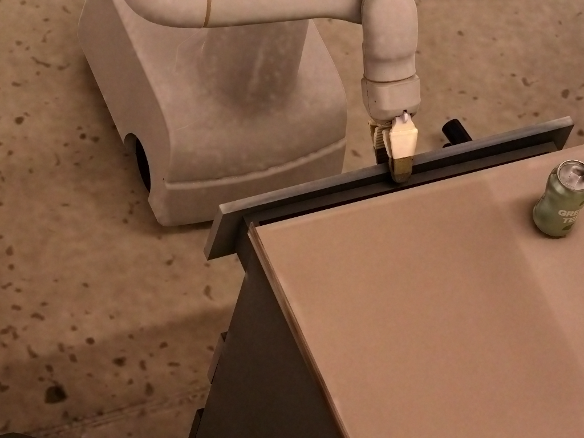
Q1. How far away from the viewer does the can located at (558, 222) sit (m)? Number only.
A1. 3.19

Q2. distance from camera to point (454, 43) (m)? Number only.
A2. 4.51

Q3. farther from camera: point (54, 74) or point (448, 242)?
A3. point (54, 74)

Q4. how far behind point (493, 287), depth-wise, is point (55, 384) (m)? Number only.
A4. 0.75

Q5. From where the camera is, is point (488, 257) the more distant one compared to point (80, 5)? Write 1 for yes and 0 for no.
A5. 0

